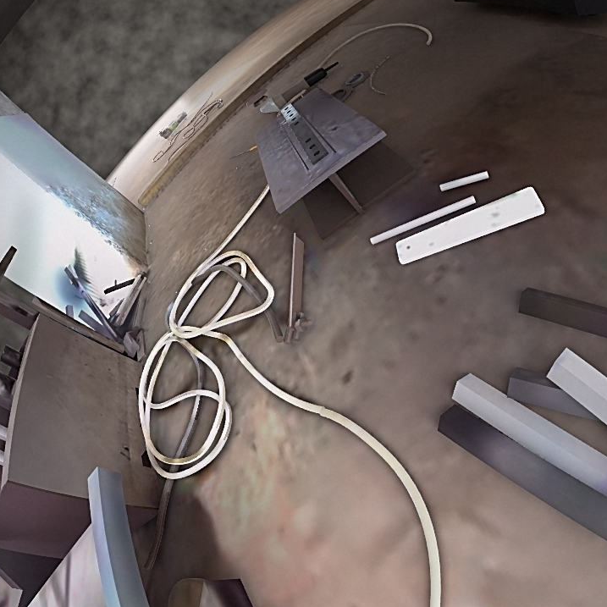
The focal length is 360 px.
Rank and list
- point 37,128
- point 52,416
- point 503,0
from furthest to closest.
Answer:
point 37,128, point 503,0, point 52,416

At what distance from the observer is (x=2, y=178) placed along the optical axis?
712mm

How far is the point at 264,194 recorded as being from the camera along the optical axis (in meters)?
0.796

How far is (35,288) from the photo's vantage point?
0.966 metres

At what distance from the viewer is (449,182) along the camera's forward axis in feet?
1.503

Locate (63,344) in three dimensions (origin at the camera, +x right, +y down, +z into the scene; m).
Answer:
(-0.494, 0.090, 0.620)

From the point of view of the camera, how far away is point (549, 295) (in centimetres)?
30.2

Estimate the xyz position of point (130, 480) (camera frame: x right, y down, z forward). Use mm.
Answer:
(-296, 301, 509)

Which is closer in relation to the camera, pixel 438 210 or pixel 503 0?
pixel 438 210

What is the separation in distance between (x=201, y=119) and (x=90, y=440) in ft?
6.534

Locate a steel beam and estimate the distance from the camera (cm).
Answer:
(331, 186), 63.7 cm

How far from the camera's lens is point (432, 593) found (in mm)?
233

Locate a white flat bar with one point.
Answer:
(487, 223)

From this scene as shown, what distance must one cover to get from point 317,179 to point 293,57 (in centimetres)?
140.4

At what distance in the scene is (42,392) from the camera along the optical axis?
494 millimetres

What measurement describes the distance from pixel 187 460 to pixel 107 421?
20.7cm

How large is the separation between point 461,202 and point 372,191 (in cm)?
16.7

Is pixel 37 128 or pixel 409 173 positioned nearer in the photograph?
pixel 409 173

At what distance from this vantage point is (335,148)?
1.682 ft
